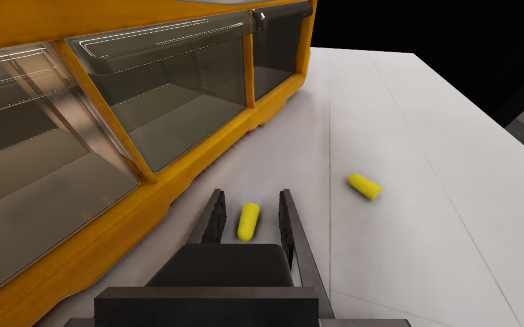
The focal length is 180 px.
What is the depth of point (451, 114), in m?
0.233
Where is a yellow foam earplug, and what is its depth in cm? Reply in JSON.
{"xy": [243, 233], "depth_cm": 11.3}
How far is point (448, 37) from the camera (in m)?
1.036
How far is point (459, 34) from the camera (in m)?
1.032
